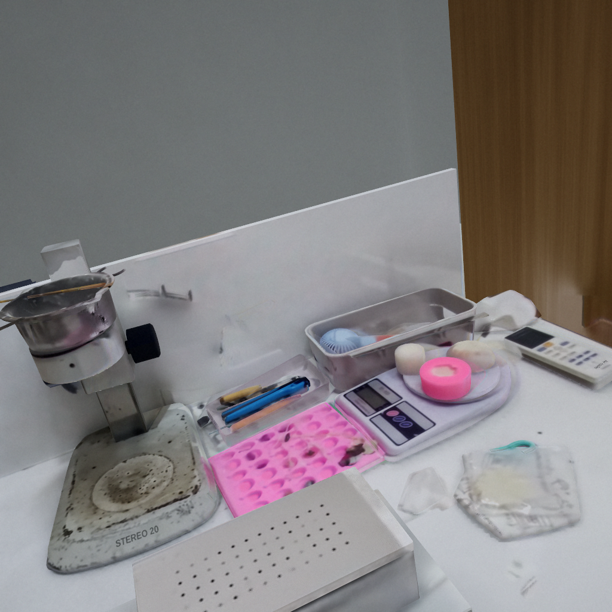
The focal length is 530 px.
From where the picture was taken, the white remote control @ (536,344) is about 75.3 cm away.
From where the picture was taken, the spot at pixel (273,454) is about 65.3 cm away.
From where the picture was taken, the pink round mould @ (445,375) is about 66.6 cm away.
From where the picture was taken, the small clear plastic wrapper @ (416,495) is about 54.5 cm away.
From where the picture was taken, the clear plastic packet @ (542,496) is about 52.3 cm away.
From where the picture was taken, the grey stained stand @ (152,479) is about 63.1 cm away.
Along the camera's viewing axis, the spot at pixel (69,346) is 51.1 cm out.
